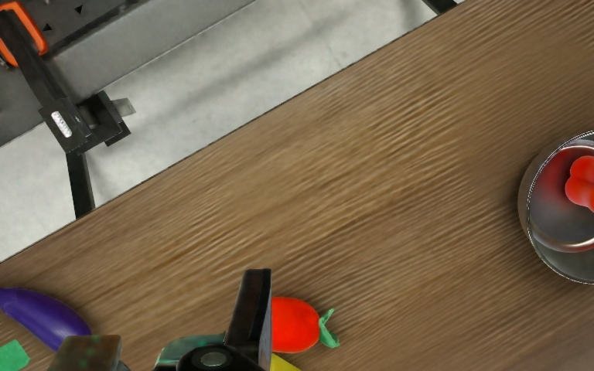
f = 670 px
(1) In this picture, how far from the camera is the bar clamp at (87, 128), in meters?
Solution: I'd estimate 0.454 m.
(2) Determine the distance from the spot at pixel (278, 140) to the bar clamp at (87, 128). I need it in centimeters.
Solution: I get 14.3 cm.
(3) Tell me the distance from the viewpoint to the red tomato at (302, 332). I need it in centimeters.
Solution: The camera is 49.7 cm from the red tomato at (302, 332).
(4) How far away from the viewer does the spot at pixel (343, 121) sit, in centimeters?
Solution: Roughly 51.8 cm from the viewpoint.
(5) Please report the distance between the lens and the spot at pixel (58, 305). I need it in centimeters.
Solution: I'd say 50.7 cm.
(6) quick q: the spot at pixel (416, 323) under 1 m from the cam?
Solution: Yes.
